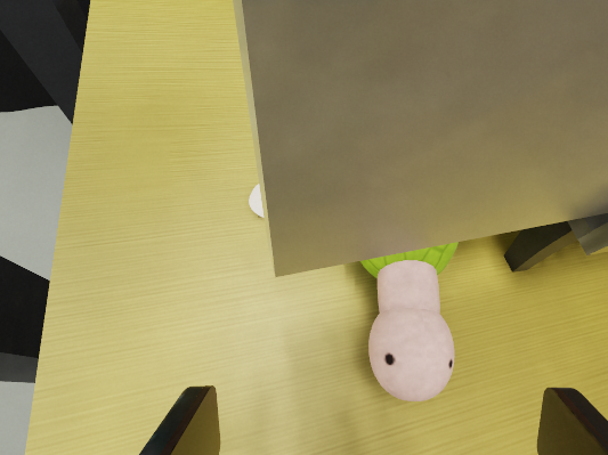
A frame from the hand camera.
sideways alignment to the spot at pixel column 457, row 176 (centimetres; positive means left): -3.6
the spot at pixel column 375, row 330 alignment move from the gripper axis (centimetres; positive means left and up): -1.3, -6.1
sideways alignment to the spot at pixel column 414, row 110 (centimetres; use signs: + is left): -1.0
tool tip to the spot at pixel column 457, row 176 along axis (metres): 0.051
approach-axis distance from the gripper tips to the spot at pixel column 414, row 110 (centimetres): 1.2
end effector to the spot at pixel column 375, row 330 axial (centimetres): 13.9
